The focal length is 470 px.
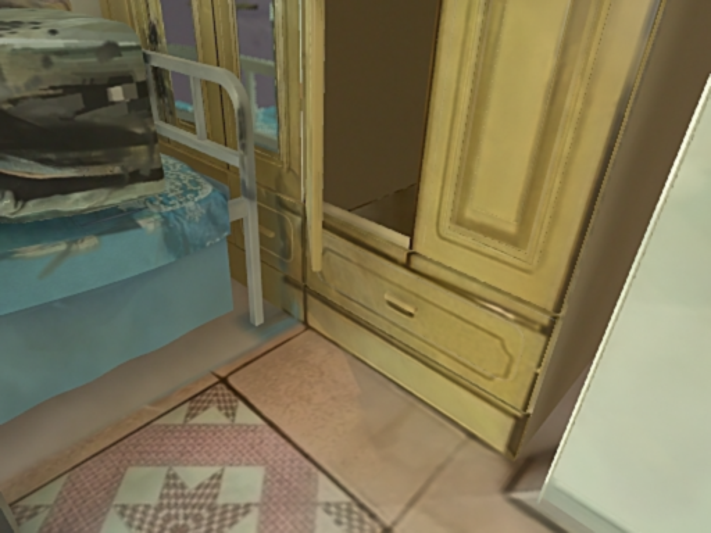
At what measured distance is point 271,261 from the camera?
1282 millimetres

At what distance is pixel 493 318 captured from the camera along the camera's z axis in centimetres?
84.9

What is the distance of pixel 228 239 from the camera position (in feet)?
4.587

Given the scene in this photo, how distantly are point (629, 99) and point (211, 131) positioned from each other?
99.3 centimetres

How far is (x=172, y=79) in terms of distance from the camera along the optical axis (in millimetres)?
1271

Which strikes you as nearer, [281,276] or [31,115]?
[31,115]

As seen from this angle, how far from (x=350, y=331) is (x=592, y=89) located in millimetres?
742

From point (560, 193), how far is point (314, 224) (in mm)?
383

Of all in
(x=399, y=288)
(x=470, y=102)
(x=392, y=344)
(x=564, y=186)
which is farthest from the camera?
(x=392, y=344)

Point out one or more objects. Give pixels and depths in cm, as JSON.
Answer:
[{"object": "yellow wardrobe drawer", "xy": [463, 342], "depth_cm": 91.8}, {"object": "wardrobe door", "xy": [543, 179], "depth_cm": 69.8}]

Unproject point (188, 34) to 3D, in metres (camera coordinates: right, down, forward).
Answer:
(-0.412, -0.573, 1.163)

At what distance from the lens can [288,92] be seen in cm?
100.1

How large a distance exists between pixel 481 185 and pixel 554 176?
0.118 m

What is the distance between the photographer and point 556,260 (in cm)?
73.0

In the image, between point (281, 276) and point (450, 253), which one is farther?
point (281, 276)

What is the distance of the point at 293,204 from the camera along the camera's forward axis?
1.126m

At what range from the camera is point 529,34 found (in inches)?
25.03

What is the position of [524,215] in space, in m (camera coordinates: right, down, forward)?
(0.264, -0.079, 0.739)
